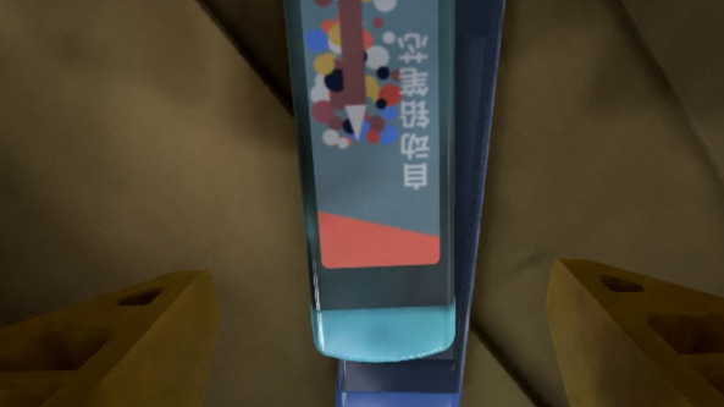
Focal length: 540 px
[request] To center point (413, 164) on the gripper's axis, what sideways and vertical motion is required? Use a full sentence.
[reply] The gripper should go 0.007 m to the right and 0.015 m up.
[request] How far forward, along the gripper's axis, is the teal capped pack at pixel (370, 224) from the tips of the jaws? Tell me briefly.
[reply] Approximately 0.014 m.
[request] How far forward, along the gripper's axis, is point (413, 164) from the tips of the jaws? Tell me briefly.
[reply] I'd say 0.017 m.
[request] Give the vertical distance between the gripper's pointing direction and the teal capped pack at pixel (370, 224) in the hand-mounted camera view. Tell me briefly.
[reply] 0.003 m up.
